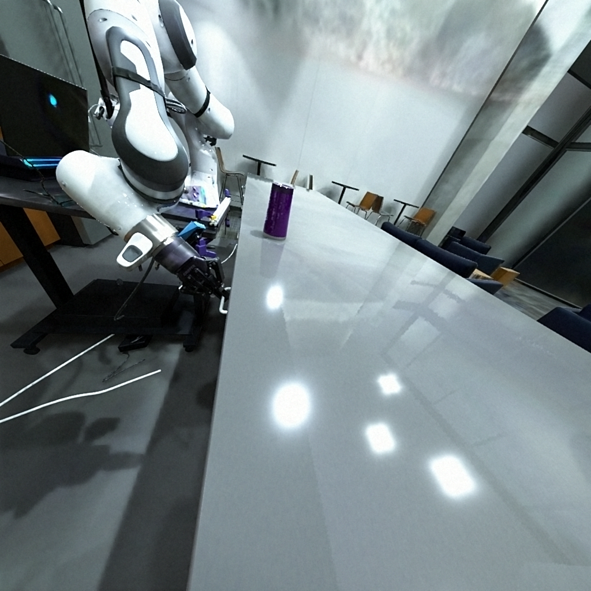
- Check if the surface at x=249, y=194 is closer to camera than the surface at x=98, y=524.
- No.
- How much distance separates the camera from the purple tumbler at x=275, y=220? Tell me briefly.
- Depth: 56 cm.
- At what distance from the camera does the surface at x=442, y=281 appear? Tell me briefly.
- It's roughly 68 cm from the lens.
